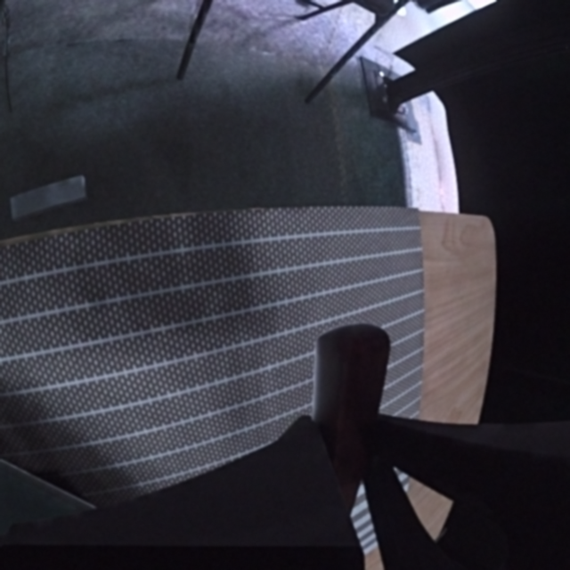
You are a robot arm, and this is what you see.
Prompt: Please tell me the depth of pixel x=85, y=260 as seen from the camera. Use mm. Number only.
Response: 77

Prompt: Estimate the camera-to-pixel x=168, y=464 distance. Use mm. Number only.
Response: 93

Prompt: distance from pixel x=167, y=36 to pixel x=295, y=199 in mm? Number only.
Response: 640

